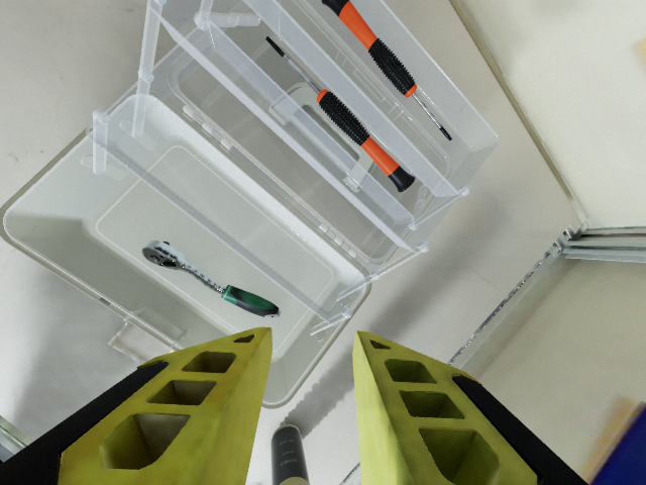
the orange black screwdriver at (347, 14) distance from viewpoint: 17.5 cm
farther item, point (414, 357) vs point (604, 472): point (604, 472)
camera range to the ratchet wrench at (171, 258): 23.9 cm
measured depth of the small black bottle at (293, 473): 22.8 cm
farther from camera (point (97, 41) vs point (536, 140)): point (536, 140)
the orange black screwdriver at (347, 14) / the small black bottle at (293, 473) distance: 39.1 cm
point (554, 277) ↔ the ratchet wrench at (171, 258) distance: 59.6 cm
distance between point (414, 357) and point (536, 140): 48.8 cm
